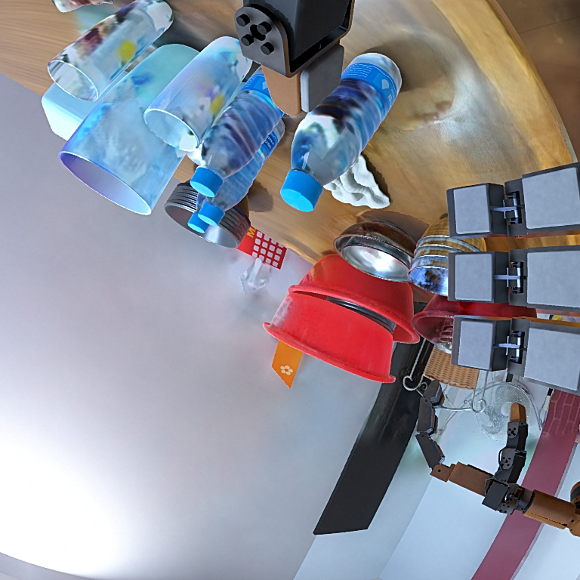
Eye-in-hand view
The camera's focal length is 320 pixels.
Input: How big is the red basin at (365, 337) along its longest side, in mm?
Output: 320 mm.
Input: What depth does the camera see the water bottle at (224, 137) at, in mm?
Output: 272 mm.
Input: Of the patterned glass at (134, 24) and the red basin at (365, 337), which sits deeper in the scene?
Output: The red basin.
